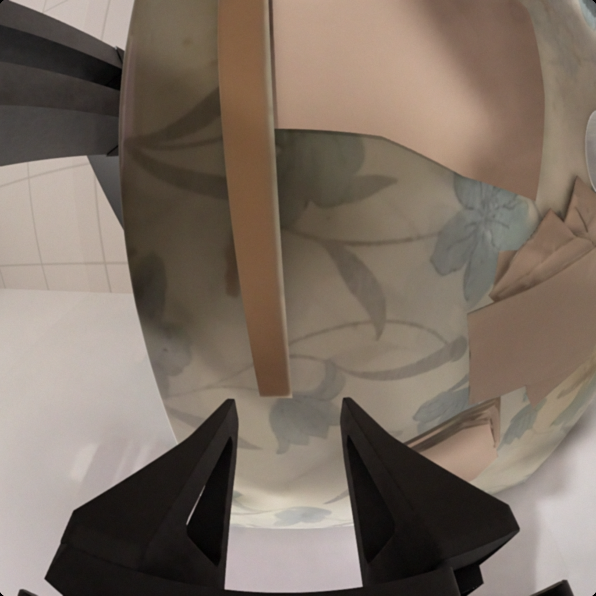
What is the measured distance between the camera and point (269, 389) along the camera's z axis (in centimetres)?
19.7

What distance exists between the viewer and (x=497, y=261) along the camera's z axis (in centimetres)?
16.3

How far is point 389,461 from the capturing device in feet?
0.196

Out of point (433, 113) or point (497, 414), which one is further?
point (497, 414)

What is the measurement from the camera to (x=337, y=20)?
9.8 cm

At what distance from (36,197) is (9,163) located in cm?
113.0

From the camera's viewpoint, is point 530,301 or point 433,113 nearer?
point 433,113

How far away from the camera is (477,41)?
0.098m

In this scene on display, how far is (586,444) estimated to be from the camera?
0.856 ft

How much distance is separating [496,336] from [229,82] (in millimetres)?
239

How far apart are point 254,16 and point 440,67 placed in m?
0.102

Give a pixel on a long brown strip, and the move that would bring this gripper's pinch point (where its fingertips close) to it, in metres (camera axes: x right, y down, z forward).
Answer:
[258,291], offset (-0.019, -0.048, 0.055)

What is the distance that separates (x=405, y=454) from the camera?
0.202 ft

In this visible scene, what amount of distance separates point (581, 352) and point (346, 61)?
1.148ft

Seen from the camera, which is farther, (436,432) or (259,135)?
(436,432)

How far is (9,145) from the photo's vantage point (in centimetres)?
12.0

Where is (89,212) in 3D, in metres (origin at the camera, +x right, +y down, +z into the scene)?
(-0.800, -0.329, 0.872)

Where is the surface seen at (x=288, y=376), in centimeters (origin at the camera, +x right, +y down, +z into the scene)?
(-0.7, 5.4, 19.2)
